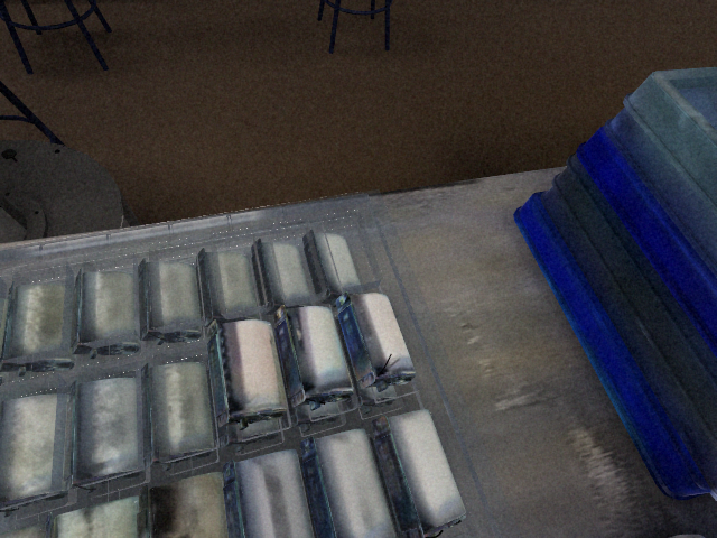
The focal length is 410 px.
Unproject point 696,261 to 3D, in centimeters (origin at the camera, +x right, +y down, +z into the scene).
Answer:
(23.3, -0.5, 28.0)

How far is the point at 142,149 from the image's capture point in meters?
1.44

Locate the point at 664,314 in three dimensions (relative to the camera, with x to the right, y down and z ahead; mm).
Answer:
(240, 36, 318)

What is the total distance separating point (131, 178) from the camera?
136.6 centimetres

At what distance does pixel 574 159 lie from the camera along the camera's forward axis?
0.39m

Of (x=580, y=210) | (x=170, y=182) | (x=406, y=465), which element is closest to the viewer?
(x=406, y=465)

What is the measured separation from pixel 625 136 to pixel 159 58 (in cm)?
189.2

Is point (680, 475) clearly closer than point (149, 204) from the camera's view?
Yes

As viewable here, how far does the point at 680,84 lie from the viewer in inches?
12.06

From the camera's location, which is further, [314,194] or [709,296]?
[314,194]

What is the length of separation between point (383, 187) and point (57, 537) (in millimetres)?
1340

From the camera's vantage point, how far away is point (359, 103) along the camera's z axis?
1.68m

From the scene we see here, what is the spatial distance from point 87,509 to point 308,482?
12.5 cm

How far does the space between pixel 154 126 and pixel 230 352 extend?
150.5 centimetres

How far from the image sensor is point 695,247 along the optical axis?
28.4cm

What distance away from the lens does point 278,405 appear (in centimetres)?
27.8

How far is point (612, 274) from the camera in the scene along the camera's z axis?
36.3 cm
